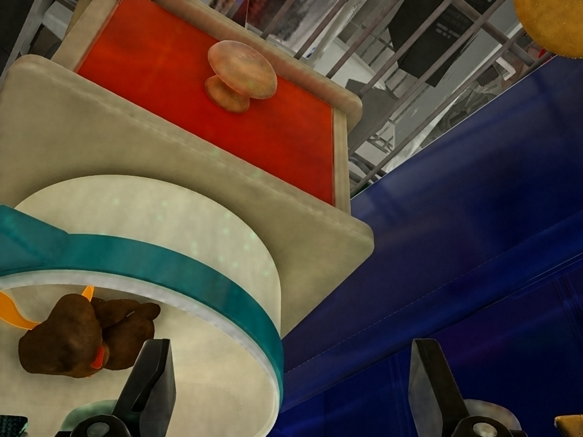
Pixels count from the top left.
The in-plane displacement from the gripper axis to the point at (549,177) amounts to 105 mm right and 34 mm up.
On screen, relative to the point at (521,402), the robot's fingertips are higher.
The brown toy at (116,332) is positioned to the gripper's left.
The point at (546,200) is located 126 mm from the end effector's fingertips.
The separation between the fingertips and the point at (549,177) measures 136 mm.
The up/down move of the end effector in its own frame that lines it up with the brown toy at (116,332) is 32 mm down.
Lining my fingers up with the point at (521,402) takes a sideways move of 126 mm right.
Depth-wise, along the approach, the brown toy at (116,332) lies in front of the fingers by 70 mm.
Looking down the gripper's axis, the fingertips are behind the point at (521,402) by 122 mm.
